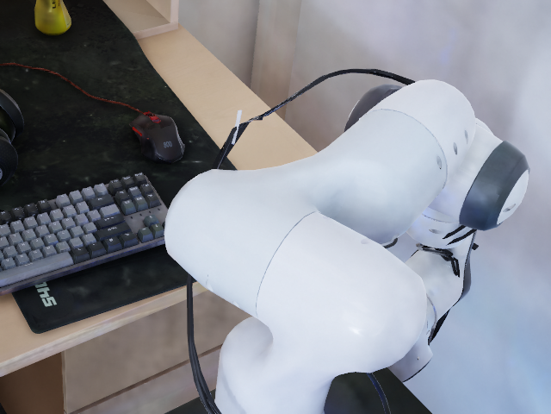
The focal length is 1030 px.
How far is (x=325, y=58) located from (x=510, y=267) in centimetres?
60.0

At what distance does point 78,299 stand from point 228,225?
544mm

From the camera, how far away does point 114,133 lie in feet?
5.430

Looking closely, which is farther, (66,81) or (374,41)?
(374,41)

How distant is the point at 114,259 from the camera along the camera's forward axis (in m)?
1.429

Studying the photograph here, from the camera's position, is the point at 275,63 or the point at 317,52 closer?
the point at 317,52

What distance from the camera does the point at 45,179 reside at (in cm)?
155.3

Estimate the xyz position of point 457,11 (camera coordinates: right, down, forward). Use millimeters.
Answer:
(314, -336, 1784)

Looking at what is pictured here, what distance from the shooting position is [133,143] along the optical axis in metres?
1.641

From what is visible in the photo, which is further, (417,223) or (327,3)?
(327,3)

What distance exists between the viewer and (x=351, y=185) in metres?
0.955

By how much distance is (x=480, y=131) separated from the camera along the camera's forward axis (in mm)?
1144

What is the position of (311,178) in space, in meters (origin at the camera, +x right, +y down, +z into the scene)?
(0.032, -0.025, 0.938)

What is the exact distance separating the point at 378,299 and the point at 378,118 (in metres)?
0.230

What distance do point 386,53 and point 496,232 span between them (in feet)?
1.319

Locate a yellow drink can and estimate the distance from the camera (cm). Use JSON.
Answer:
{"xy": [51, 23], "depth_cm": 178.9}

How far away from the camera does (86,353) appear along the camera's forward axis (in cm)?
164.1

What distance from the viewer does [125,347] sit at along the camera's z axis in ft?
5.552
